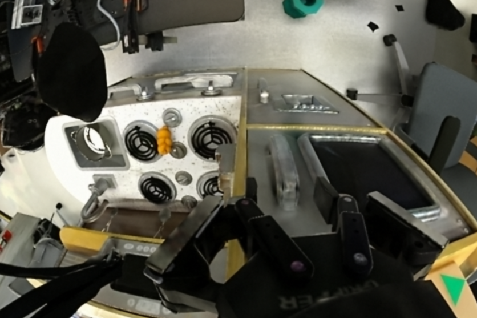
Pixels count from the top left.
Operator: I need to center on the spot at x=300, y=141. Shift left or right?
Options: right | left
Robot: right
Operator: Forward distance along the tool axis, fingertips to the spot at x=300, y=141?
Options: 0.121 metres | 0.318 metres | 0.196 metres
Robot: 0.121 metres
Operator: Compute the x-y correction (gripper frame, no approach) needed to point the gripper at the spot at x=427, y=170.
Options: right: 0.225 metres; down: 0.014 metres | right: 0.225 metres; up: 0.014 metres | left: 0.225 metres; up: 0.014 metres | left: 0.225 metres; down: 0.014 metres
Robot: right: 0.225 metres; down: 0.014 metres
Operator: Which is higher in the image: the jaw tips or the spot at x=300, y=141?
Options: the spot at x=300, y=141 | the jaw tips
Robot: the spot at x=300, y=141
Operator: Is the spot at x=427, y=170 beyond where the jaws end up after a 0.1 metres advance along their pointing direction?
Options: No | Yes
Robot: No
